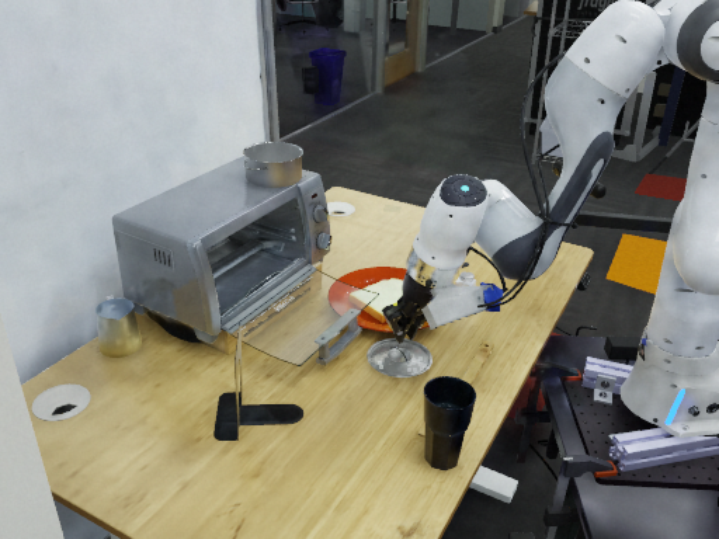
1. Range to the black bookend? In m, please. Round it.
1.2
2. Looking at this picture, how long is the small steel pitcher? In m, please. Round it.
0.1
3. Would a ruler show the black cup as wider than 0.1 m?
No.
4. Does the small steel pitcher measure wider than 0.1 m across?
No.
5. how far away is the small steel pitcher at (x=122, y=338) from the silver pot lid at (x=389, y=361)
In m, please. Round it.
0.5
